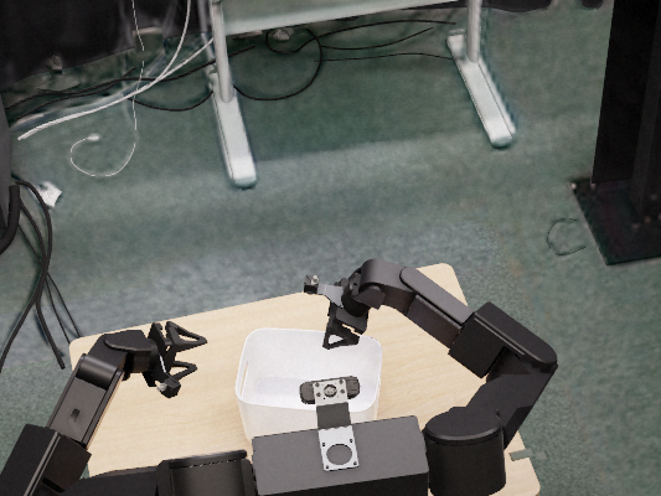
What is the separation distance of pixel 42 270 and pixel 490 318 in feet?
5.784

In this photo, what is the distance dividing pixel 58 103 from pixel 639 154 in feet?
5.671

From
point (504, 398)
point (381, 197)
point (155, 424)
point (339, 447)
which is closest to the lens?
point (339, 447)

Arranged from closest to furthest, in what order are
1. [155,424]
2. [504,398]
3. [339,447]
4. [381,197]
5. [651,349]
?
[339,447] < [504,398] < [155,424] < [651,349] < [381,197]

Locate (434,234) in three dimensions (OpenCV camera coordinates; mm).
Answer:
(285, -36, 4149)

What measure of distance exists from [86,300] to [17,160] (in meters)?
0.600

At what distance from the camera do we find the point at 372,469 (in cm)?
230.0

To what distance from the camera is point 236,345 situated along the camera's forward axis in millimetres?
3053

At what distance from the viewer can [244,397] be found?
2.874 meters

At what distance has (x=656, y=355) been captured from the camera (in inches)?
151.09

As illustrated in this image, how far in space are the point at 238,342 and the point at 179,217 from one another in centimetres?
122.7

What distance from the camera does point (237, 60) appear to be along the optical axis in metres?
4.678

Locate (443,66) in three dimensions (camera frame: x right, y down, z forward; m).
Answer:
(0.344, -0.553, 4.624)

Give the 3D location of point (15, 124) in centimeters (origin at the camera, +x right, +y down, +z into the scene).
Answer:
(-93.2, -36.5, 451.4)

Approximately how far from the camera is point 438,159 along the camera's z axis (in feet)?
14.270

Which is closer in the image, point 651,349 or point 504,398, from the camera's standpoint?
point 504,398

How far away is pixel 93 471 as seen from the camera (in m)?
2.858

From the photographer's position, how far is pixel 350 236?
4.157 m

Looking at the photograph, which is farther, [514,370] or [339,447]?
[514,370]

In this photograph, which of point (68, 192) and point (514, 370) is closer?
point (514, 370)

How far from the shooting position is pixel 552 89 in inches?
178.49

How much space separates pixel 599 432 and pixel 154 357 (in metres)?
1.410

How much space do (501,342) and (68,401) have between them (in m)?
0.752
